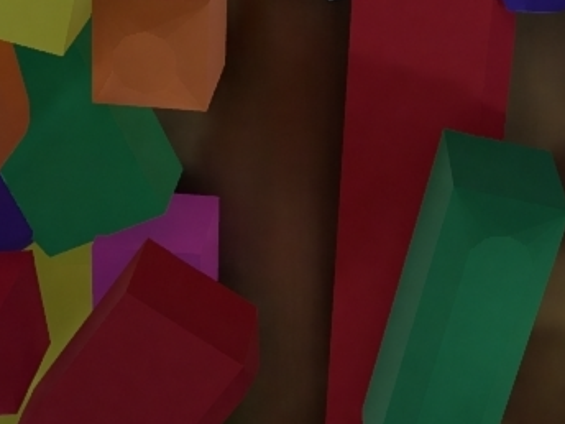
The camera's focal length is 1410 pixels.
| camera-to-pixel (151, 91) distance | 9.6 centimetres |
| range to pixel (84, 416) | 10.1 centimetres |
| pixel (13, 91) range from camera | 9.7 centimetres |
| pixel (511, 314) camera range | 9.3 centimetres |
